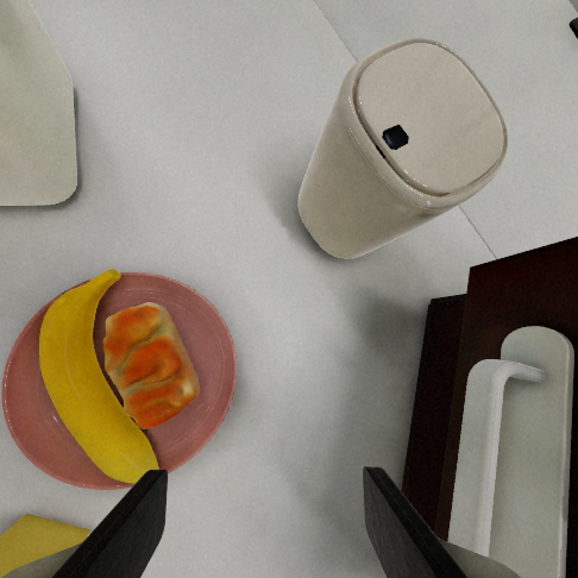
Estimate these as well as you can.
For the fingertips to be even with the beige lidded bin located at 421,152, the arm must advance 5 cm.
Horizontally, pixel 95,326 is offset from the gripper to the left.
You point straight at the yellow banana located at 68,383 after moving 17 cm left and 1 cm up.
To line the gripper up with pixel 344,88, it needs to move 5 cm right.
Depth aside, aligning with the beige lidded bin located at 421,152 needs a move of 11 cm right and 18 cm up.
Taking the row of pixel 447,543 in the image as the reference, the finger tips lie above it.
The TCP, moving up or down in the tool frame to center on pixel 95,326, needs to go 6 cm up.
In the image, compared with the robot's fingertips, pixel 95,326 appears higher.
